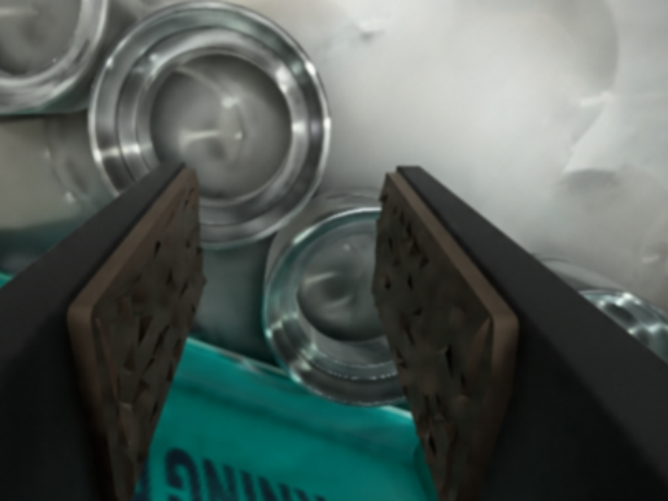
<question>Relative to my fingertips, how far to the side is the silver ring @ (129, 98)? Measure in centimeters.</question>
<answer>5.1 centimeters to the left.</answer>
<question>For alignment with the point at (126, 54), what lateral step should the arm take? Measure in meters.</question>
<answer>0.049 meters to the left.</answer>
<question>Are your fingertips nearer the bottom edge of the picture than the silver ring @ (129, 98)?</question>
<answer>Yes.</answer>
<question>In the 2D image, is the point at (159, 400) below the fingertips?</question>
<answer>Yes.</answer>
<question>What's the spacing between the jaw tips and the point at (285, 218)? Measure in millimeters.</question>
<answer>61 millimeters.</answer>
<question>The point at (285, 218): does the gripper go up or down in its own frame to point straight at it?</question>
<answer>Down.</answer>
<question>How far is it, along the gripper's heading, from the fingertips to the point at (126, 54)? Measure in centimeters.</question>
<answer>6.8 centimeters.</answer>
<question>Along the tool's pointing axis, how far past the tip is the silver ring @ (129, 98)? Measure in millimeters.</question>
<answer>71 millimeters.</answer>
